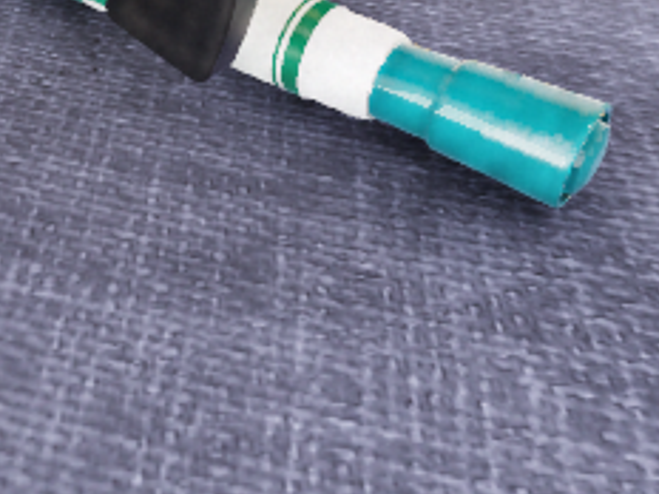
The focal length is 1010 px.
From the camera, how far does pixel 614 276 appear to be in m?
0.164

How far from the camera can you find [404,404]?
0.458 feet

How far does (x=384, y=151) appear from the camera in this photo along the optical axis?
0.179m

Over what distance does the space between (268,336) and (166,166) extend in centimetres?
4.0

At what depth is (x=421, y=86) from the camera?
171 mm

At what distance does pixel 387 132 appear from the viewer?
183 mm

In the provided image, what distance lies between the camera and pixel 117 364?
137 mm

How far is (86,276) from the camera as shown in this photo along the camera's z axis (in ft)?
0.484

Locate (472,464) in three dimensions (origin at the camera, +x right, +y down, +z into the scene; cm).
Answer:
(1.7, 2.7, 13.4)

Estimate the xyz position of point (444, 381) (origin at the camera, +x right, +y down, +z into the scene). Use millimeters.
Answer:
(15, 18, 144)

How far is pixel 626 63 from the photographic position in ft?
0.684
